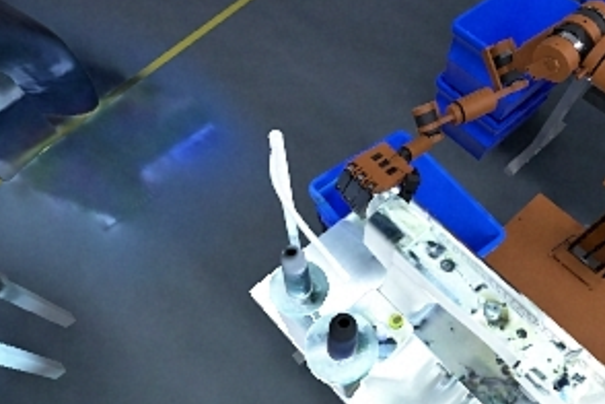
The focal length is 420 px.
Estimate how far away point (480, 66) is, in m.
1.815
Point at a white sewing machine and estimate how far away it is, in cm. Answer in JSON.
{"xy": [439, 312], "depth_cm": 107.8}
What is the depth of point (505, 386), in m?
1.006
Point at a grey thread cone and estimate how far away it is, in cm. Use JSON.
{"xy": [291, 266], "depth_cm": 63.7}
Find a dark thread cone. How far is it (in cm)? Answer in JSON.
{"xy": [338, 337], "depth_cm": 59.3}
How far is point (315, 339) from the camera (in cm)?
73.0
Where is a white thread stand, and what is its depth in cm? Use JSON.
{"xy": [278, 291], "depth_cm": 76.4}
